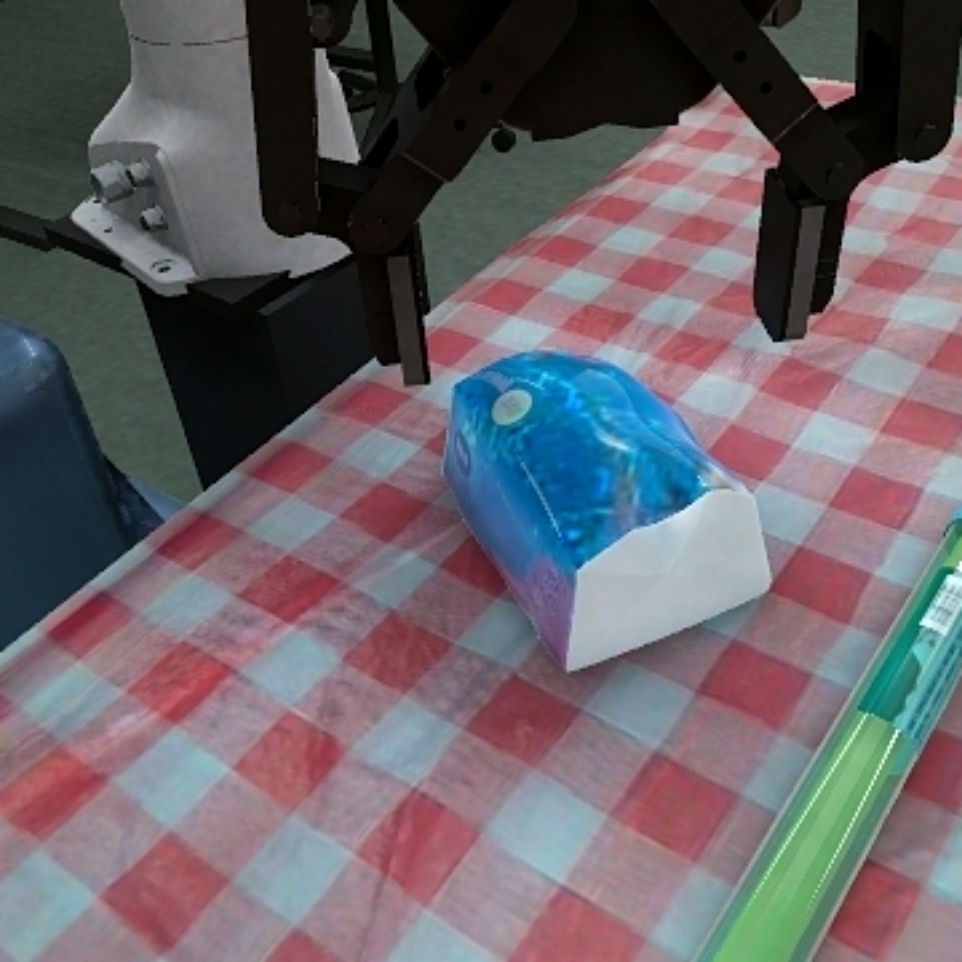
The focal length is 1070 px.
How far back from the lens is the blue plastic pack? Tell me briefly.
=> The range from the camera to the blue plastic pack is 407 mm.
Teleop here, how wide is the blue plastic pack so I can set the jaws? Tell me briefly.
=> The blue plastic pack is approximately 97 mm in width.
